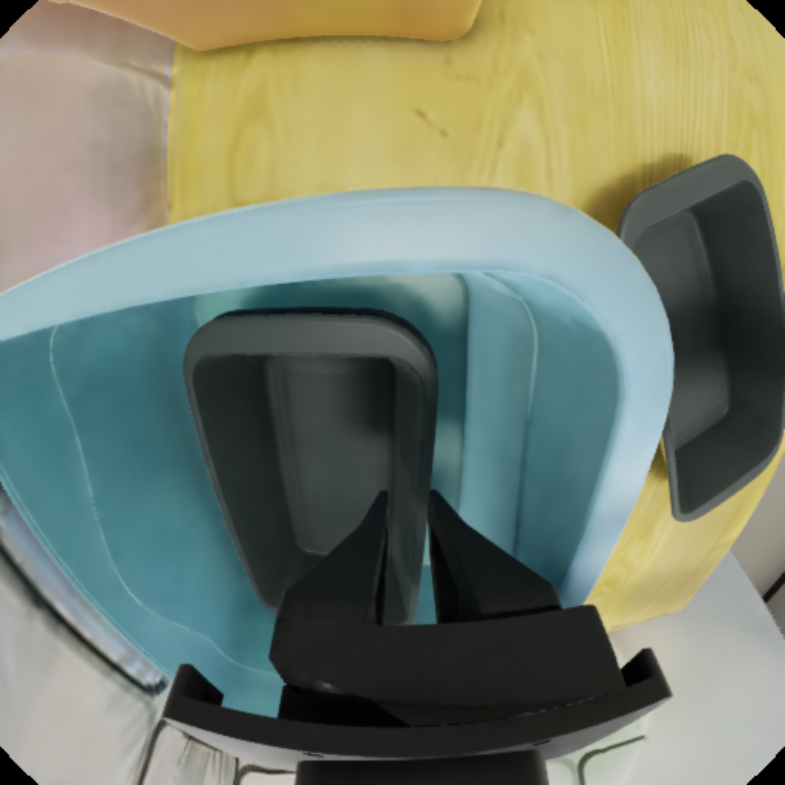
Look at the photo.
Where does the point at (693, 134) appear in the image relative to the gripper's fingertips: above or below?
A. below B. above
B. above
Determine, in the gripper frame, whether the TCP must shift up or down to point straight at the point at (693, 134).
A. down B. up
B. up
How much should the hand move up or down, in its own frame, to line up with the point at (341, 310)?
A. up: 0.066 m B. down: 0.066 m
A. up: 0.066 m
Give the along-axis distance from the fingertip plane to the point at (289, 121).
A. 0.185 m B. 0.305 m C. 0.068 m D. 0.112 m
D. 0.112 m
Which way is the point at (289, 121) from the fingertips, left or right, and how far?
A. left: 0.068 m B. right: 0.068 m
A. left: 0.068 m
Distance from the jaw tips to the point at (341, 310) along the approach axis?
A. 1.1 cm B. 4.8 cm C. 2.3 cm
B. 4.8 cm
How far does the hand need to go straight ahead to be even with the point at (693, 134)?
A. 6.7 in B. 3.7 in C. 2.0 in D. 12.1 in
B. 3.7 in
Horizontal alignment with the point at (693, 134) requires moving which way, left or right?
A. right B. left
A. right
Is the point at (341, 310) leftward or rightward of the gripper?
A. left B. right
A. left
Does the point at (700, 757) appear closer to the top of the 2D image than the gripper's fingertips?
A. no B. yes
A. no
